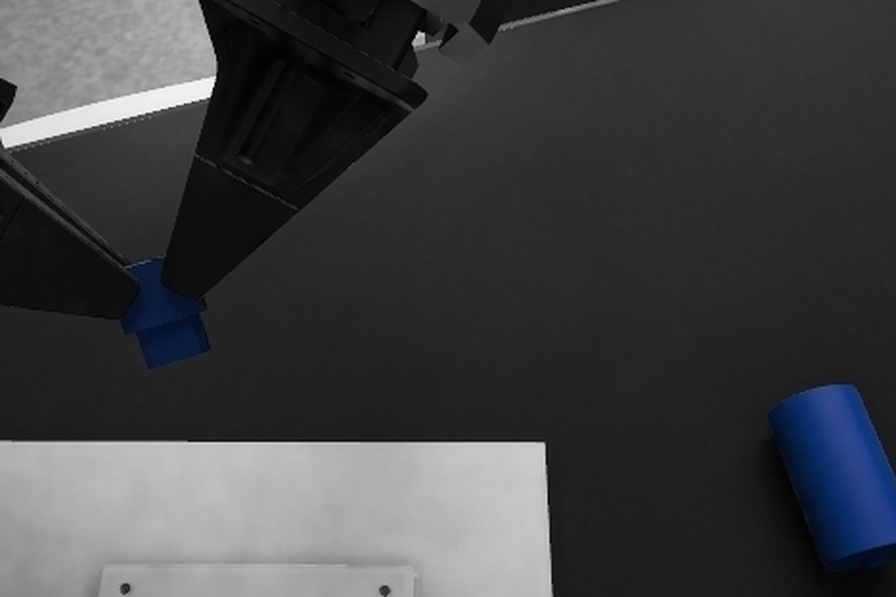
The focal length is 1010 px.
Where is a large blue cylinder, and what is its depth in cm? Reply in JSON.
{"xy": [851, 521], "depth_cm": 33.8}
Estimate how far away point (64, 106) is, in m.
1.616
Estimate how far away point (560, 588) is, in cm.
36.0
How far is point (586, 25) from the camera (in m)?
0.493
